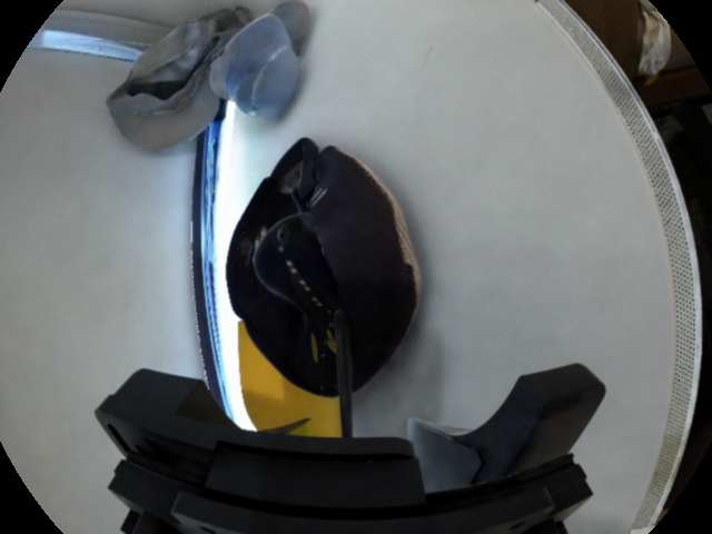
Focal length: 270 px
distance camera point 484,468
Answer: 2.0 in
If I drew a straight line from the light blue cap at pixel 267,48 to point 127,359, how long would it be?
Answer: 15.0 in
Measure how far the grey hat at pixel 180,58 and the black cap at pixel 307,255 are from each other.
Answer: 15.4 in
